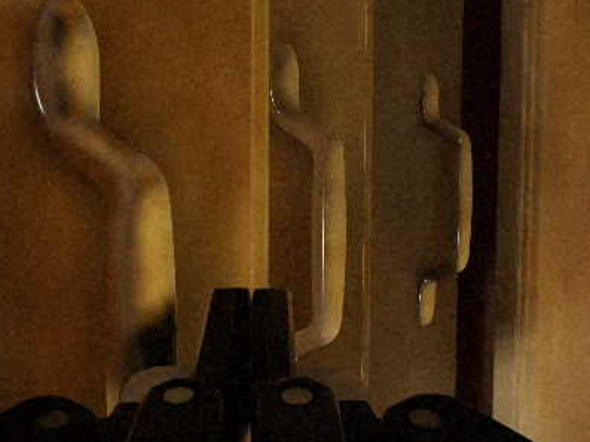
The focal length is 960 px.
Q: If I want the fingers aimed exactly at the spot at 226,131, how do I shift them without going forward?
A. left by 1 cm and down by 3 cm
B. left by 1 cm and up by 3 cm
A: B
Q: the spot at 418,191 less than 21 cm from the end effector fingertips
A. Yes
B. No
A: B
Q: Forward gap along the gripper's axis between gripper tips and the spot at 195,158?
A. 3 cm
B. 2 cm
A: A
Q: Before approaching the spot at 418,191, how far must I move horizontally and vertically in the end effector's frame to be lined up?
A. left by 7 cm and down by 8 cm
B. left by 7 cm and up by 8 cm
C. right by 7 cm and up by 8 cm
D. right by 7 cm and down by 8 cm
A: D
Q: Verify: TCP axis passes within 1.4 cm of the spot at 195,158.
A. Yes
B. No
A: B
